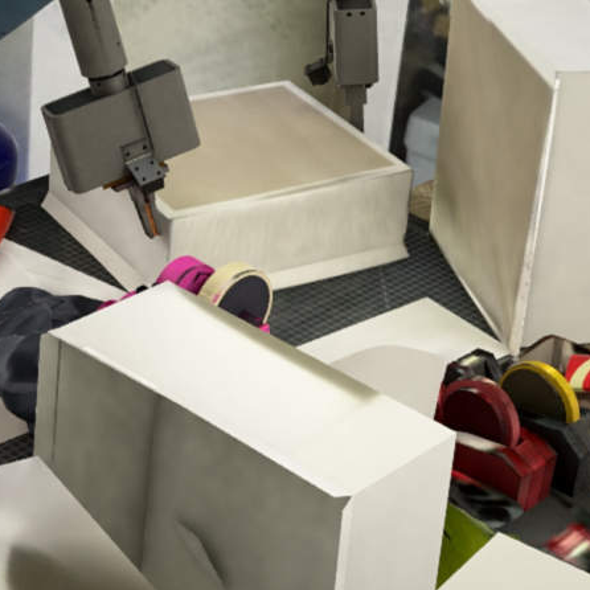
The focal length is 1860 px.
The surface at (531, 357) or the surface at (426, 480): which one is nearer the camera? surface at (426, 480)
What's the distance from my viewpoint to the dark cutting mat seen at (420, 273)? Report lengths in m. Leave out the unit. 2.0
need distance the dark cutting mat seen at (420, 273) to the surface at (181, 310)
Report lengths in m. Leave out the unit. 0.8
